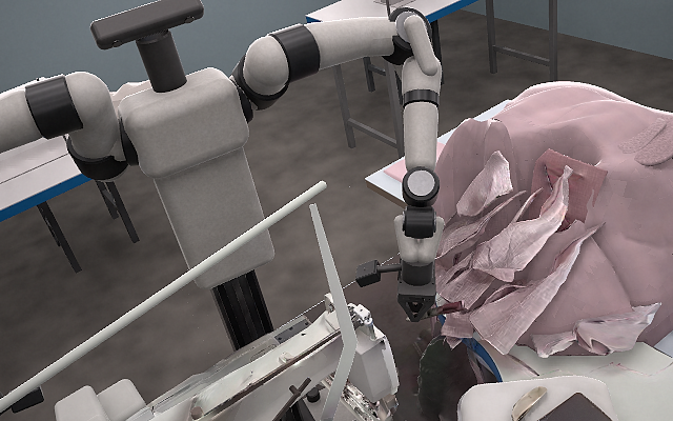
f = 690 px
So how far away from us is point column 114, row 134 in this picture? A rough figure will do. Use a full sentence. Point column 114, row 134 is at a depth of 113 centimeters.
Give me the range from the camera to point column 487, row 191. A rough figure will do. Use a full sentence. From the look of it, point column 487, row 191 is 142 centimeters from the camera.
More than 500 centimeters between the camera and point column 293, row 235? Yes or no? No
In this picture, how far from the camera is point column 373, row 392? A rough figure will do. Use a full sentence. The estimated depth of point column 373, row 392 from the camera is 113 centimeters.
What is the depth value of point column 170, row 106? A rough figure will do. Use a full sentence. The z-distance from the camera to point column 170, row 106 is 113 centimeters.
